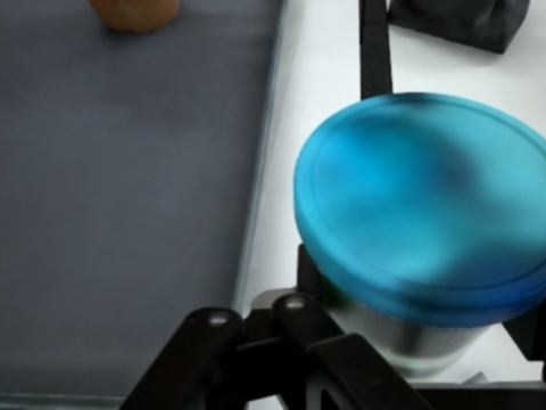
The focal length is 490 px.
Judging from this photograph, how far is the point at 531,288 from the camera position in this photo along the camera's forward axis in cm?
9.9

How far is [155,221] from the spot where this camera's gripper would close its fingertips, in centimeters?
15.1

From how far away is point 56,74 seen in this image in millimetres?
363

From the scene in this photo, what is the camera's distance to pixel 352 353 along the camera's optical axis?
93mm

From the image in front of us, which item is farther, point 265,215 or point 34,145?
point 34,145

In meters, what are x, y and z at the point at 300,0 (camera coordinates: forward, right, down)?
(0.407, 0.024, -0.171)

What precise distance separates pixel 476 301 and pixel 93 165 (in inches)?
10.14

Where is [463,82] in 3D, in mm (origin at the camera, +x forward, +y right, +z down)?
(341, 136, -88)

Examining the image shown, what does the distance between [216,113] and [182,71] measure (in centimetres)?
5.5

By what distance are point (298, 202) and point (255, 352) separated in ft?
0.120

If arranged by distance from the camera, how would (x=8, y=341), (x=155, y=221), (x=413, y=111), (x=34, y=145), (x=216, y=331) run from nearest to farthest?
1. (x=216, y=331)
2. (x=413, y=111)
3. (x=8, y=341)
4. (x=155, y=221)
5. (x=34, y=145)

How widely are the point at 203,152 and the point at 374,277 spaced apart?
215mm

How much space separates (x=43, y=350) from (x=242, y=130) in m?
0.164

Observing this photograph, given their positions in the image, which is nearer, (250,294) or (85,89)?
(250,294)

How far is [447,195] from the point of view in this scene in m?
0.117

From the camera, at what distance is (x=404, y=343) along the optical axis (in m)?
0.127

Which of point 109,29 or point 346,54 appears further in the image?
point 109,29

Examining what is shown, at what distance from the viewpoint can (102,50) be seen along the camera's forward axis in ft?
1.236

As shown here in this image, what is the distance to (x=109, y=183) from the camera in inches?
11.49

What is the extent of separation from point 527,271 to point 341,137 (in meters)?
0.057

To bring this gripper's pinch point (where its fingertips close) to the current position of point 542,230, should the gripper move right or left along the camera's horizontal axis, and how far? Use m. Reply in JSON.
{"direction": "right", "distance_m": 0.018}

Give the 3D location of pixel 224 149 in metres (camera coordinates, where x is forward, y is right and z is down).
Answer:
(0.302, -0.029, -0.034)

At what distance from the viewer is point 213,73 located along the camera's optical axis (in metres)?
0.350

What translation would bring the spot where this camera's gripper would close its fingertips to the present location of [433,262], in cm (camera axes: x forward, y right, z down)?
(-6.2, -0.9, -0.7)

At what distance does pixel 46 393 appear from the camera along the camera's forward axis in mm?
217

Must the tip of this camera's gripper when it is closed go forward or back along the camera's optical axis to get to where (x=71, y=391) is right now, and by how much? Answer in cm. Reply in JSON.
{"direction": "forward", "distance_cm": 5.0}

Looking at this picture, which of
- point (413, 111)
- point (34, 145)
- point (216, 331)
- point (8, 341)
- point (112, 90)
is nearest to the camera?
point (216, 331)
